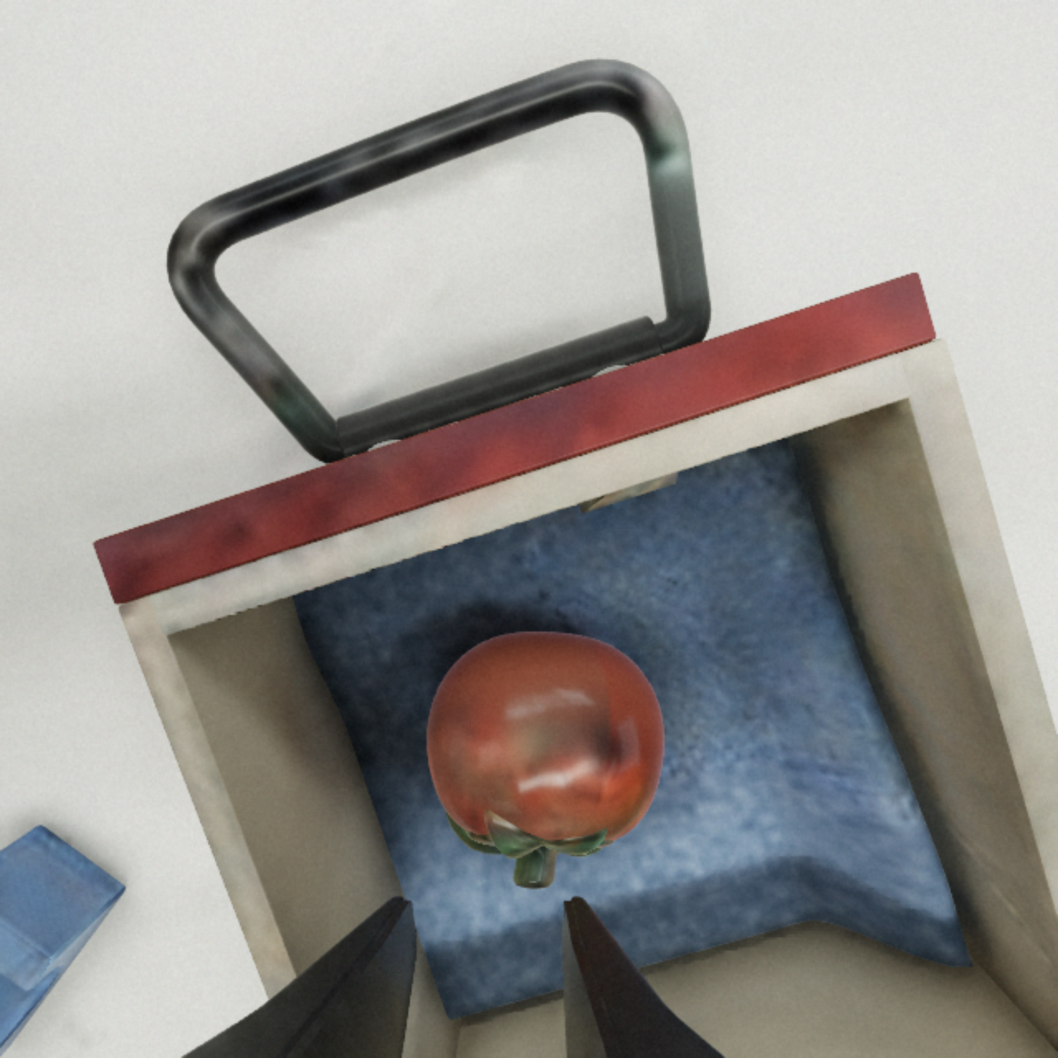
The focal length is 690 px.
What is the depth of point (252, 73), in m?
0.173
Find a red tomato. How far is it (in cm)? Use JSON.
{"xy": [536, 746], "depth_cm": 10.3}
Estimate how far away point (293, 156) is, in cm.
17.4
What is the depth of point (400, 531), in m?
0.091
